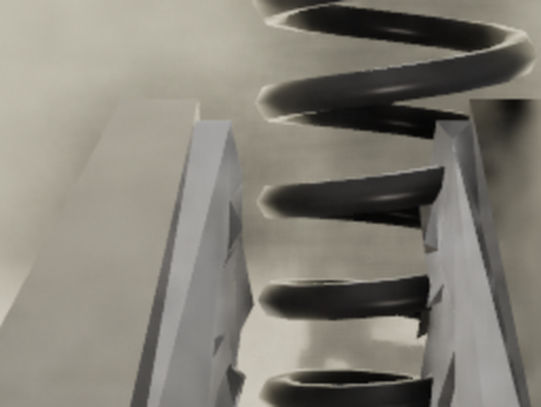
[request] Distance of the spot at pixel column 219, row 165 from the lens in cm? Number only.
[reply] 7.8
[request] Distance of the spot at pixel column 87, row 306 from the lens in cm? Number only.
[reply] 6.4
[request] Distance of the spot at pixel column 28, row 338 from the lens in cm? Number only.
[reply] 6.2
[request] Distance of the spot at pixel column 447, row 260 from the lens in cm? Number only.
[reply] 7.3
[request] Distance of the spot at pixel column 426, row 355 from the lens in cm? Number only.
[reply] 8.1
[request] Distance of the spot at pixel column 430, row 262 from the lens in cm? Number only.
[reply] 7.9
